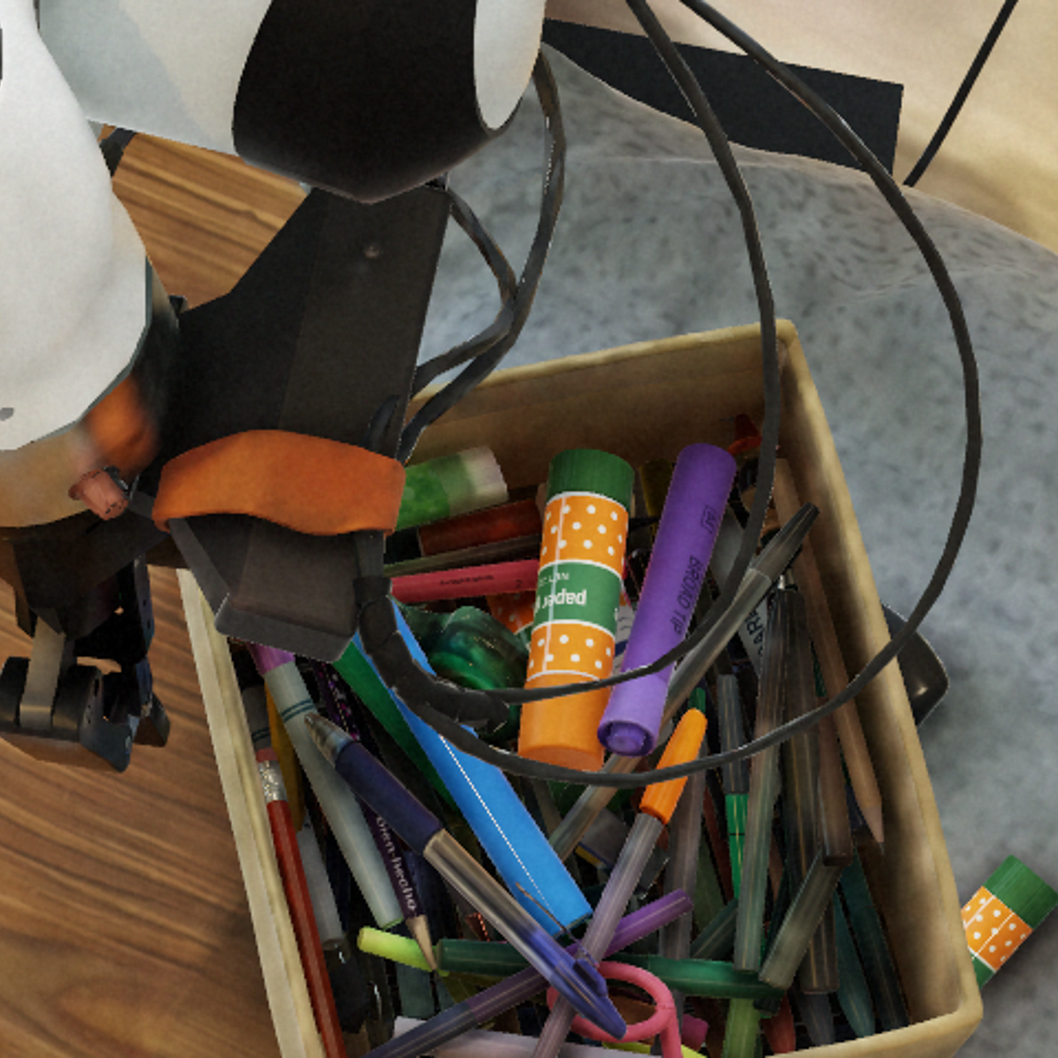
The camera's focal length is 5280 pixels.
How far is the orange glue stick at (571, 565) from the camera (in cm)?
165.4
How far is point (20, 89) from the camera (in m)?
1.26
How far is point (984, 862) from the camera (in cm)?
217.1
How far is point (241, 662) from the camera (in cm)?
168.4
